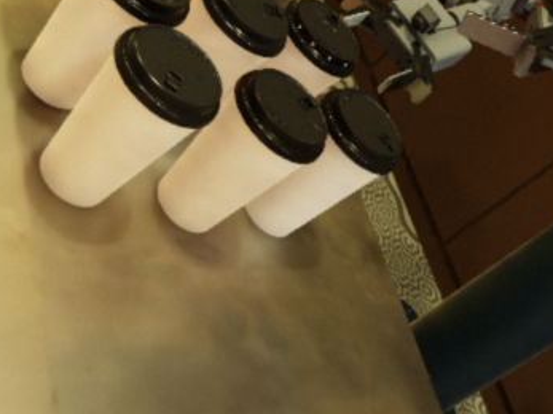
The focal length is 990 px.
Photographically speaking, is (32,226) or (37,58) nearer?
(32,226)

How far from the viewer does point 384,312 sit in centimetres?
98.7

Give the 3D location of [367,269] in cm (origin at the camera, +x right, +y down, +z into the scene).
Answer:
(9.3, 6.4, 101.0)

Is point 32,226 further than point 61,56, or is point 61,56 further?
point 61,56

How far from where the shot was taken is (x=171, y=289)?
0.81 meters

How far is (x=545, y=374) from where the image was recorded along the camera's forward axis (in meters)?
2.37

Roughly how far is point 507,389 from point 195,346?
1805 mm

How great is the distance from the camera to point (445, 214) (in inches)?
105.55

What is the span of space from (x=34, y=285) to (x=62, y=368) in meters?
0.07

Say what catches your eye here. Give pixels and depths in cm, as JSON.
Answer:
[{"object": "white cup", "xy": [131, 132], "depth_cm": 72.0}]

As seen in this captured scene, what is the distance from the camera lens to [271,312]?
872 mm

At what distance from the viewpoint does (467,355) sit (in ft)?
5.09

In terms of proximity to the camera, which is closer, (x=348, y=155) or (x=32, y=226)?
(x=32, y=226)

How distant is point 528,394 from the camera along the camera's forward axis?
2.40m

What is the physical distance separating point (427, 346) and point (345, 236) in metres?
0.63

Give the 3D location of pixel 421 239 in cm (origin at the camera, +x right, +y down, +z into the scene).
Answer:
(40.6, 9.1, 275.1)

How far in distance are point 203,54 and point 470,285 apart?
92.9 cm

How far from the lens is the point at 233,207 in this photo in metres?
0.84
